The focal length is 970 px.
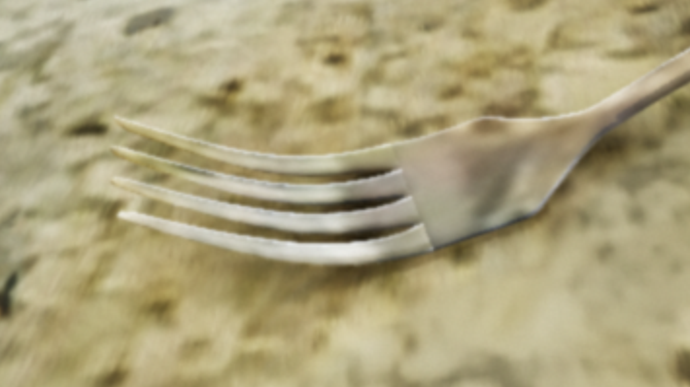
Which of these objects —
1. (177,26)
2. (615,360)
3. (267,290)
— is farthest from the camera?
(177,26)

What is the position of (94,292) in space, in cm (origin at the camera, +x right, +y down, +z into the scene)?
(-4.1, 1.6, 15.8)

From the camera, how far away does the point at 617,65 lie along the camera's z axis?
0.17 m

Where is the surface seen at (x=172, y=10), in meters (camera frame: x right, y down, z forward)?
(-0.039, -0.042, 0.219)

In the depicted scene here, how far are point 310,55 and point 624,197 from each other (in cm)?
7.3

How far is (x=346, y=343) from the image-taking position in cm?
13.9

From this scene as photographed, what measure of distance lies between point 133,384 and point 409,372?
1.61 inches

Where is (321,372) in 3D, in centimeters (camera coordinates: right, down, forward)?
(-0.3, 2.5, 13.6)

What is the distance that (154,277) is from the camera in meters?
0.16

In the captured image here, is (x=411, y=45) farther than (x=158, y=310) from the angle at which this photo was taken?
Yes

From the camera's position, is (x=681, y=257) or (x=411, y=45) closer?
(x=681, y=257)

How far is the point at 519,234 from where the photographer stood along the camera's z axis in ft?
0.48

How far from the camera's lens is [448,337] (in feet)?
0.44

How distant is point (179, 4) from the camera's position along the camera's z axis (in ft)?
0.72

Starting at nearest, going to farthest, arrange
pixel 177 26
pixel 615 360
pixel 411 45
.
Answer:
pixel 615 360 < pixel 411 45 < pixel 177 26

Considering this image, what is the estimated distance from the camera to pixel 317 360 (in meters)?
0.14

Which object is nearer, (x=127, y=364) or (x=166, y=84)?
(x=127, y=364)

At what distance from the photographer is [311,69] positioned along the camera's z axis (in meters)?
0.19

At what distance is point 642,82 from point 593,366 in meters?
0.05

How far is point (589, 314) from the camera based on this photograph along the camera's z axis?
13.2 cm

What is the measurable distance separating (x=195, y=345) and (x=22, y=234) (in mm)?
48

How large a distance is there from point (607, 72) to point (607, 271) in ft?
0.15

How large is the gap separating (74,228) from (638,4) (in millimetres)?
110
